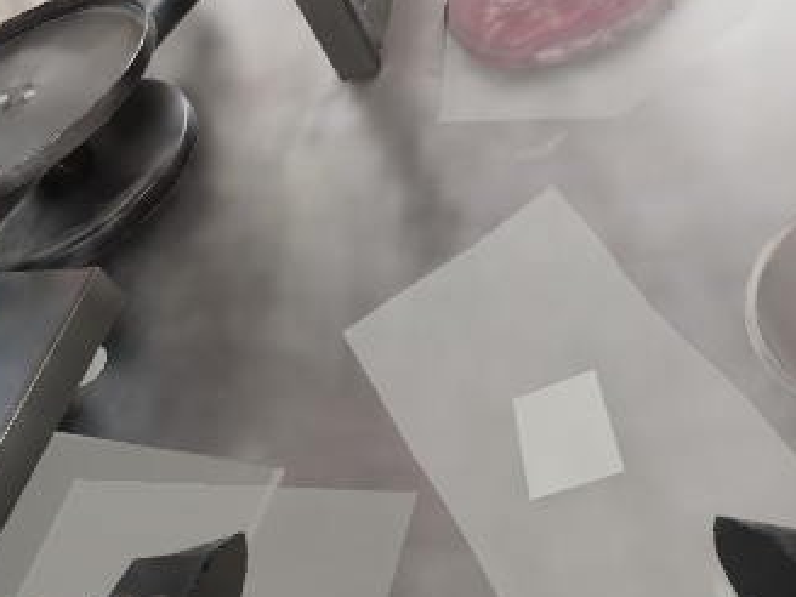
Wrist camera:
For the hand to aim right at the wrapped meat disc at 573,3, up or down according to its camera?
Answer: Up.
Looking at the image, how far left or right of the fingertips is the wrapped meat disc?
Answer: Right 5.9cm.
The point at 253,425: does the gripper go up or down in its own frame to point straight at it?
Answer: Down.
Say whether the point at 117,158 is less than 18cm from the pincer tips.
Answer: No.
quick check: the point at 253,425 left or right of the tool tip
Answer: Left.
